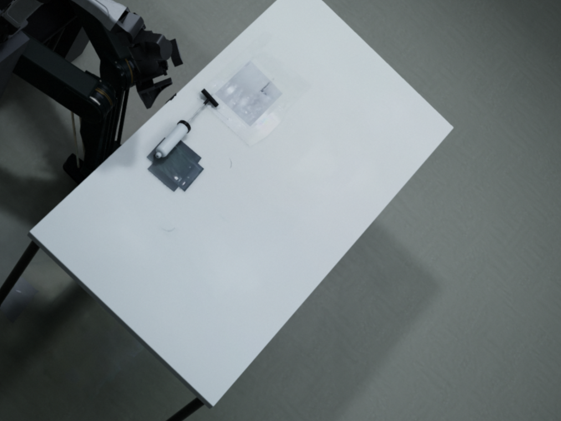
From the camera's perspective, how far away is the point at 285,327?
4.841m

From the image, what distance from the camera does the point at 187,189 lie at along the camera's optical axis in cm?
403.4

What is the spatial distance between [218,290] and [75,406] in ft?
2.605

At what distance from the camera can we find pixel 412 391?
4946 mm

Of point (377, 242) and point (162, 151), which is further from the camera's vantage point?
point (377, 242)

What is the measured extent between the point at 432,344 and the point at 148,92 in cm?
173.4

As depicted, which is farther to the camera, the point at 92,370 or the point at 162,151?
the point at 92,370

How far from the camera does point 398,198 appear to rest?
523.9 cm

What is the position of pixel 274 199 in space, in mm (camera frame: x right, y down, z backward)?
(-19, -32, -4137)

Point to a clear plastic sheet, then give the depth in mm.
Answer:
(248,91), 4245 mm

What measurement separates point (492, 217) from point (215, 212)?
1.685 metres

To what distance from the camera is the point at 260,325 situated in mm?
3960

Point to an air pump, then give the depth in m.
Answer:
[186,127], 4.064 m

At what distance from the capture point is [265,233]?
408.2cm

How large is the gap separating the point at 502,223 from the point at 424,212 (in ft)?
1.139

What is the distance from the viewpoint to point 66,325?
4.525 meters

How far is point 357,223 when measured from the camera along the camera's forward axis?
422.3 centimetres

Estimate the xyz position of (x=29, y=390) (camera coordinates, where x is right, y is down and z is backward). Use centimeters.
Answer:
(-80.3, 57.7, -439.5)

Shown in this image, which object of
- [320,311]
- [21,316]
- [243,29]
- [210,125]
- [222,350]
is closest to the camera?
[222,350]
